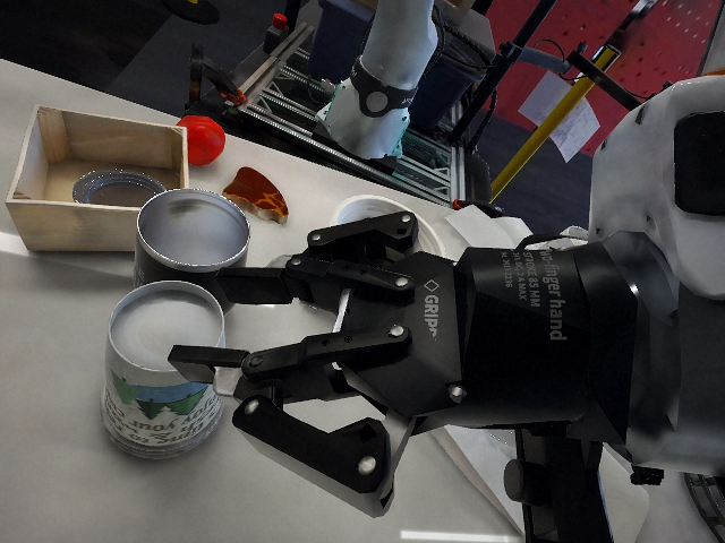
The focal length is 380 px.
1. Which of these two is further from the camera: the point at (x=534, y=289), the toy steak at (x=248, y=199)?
The toy steak at (x=248, y=199).
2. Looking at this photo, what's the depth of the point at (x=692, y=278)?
Approx. 4.3 inches.
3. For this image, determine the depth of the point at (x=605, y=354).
Approx. 4.6 inches.
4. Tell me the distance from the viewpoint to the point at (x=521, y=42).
Approx. 31.0 inches.
